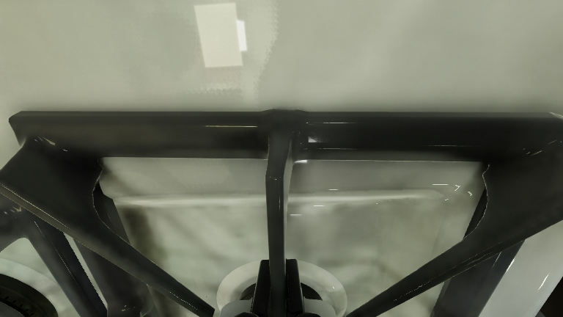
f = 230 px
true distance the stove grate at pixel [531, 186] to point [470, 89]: 0.041 m
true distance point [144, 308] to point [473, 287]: 0.199 m
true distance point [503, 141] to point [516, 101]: 0.019 m
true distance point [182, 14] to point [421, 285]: 0.138 m
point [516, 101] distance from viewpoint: 0.092 m
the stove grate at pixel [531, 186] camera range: 0.084 m
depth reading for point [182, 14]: 0.084 m
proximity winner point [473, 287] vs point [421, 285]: point [421, 285]
